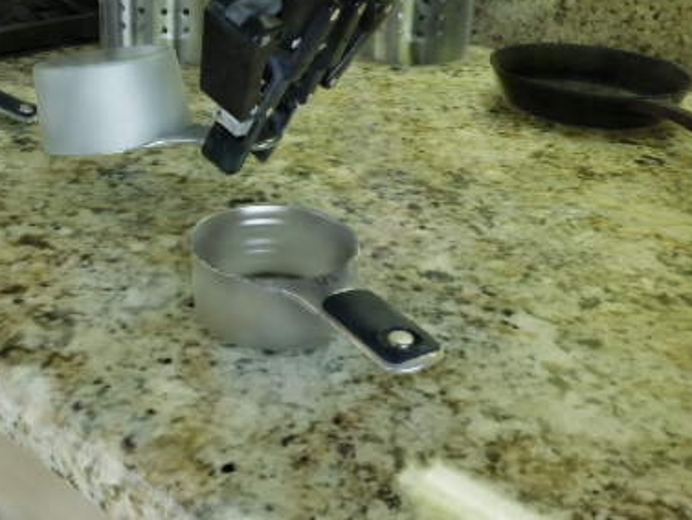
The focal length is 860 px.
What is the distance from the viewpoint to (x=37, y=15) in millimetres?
742

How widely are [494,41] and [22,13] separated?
450 millimetres

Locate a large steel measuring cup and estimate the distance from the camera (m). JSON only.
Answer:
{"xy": [120, 111], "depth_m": 0.436}

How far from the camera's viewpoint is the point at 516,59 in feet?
2.391

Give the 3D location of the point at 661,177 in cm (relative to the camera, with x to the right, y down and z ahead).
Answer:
(20.6, -5.5, 56.0)

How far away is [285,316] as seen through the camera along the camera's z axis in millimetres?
342

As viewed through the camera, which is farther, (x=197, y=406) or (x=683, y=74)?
(x=683, y=74)

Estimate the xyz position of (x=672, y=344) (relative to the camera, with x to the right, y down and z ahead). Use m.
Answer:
(0.142, 0.036, 0.379)

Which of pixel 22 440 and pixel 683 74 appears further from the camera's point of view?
pixel 683 74

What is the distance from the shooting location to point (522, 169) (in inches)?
21.83

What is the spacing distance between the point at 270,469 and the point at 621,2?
621mm

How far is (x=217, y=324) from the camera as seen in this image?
0.352 metres

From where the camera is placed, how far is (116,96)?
434mm

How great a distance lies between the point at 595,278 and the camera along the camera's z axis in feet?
1.406

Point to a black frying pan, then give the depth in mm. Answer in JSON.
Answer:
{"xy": [558, 92], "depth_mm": 618}

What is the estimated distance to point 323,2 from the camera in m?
0.369

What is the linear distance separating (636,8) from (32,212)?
56.0 cm

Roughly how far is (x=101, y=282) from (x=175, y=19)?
1.231ft
